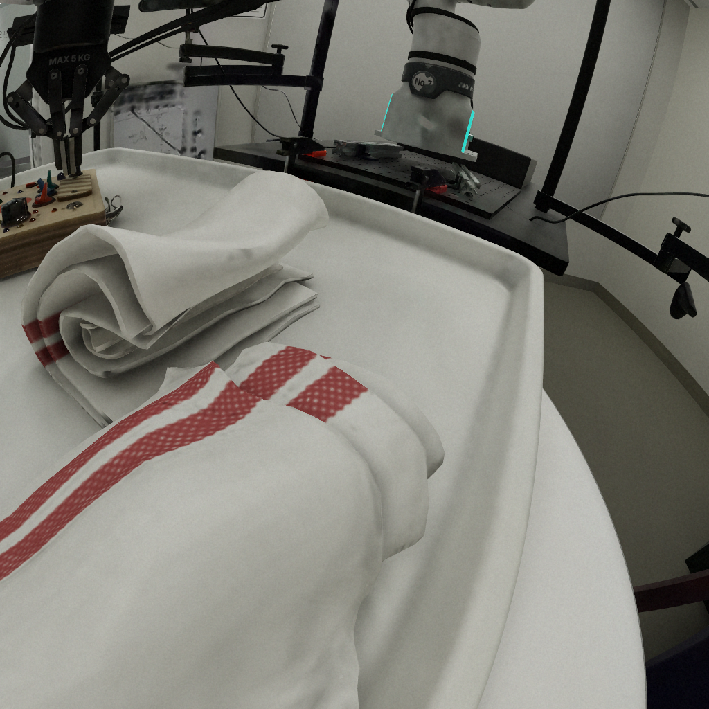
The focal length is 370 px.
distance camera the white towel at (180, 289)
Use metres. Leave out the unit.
0.107
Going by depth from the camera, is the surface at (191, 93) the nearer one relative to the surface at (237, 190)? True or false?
False.
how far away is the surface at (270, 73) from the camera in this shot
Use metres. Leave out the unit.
0.623
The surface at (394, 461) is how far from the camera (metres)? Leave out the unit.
0.074
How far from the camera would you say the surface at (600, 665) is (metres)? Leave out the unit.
0.079
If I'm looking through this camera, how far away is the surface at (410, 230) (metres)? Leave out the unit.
0.325
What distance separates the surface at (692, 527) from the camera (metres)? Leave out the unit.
0.923
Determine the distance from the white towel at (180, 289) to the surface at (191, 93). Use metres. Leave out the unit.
1.931
